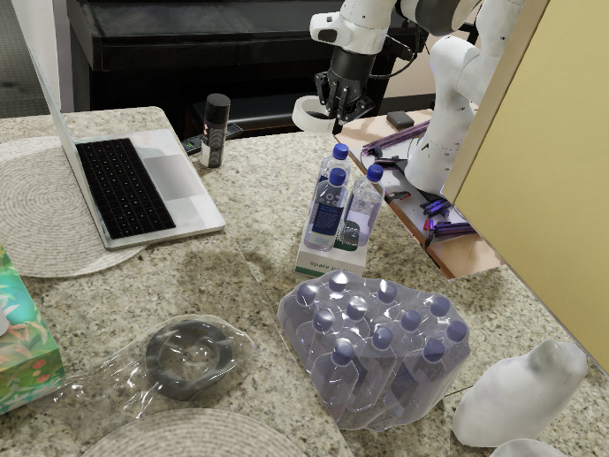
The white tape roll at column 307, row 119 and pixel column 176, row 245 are thirty-four centimetres apart.
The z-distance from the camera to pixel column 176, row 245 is one hundred twelve centimetres.
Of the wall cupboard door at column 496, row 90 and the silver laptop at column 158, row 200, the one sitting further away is the silver laptop.
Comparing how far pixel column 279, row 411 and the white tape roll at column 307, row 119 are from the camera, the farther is the white tape roll at column 307, row 119.
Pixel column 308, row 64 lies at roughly two hundred ninety-six centimetres from the camera.
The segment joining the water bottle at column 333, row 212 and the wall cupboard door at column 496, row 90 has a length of sixty-nine centimetres.
